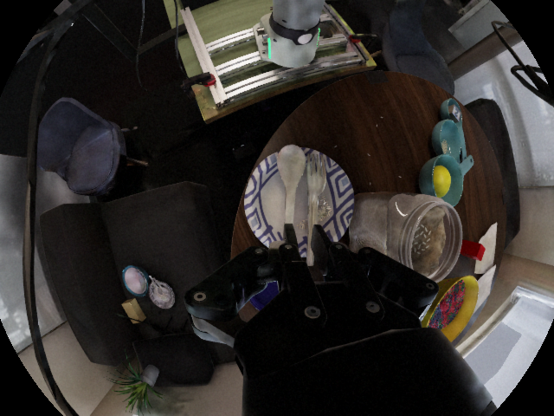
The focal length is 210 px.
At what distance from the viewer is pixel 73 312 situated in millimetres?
586

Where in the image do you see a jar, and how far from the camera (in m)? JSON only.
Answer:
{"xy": [398, 222], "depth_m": 0.180}

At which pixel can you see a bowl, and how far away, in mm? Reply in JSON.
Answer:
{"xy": [132, 282], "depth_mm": 926}

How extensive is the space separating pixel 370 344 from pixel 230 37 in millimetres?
733

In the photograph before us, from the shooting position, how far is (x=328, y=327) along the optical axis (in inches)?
2.67

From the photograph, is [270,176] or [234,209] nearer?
[270,176]

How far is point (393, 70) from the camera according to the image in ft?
3.051

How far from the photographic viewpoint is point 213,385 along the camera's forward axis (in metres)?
0.861

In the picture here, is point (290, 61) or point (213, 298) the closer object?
point (213, 298)

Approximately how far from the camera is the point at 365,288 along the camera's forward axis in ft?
0.268

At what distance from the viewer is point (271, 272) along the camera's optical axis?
11.8cm

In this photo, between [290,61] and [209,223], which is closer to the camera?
[290,61]

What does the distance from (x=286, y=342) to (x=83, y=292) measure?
1170 millimetres

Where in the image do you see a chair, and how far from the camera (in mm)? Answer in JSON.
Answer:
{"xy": [99, 159], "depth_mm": 884}

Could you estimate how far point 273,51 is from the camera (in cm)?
42.9

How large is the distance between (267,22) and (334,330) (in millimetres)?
615

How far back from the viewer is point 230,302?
7.7 centimetres

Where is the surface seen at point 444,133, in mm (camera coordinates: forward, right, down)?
(298, 337, -149)

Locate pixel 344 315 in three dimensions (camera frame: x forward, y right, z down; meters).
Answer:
(0.073, 0.028, 0.044)

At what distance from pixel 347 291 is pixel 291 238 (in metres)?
0.061

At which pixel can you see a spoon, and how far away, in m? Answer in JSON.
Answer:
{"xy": [293, 156], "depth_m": 0.261}
